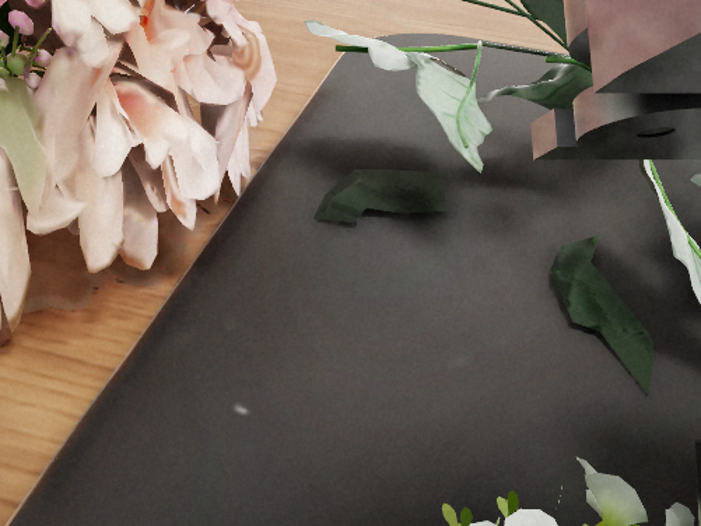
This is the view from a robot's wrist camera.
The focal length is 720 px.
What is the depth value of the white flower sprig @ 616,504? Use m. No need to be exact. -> I'd say 0.10 metres.
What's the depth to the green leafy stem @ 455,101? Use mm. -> That's 223 millimetres.
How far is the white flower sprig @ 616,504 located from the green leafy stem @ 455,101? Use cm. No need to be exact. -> Somewhere around 15 centimetres.
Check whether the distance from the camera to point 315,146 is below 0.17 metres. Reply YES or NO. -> NO
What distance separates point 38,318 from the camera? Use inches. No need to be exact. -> Its depth is about 8 inches.
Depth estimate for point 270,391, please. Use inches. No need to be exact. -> Depth: 7 inches.
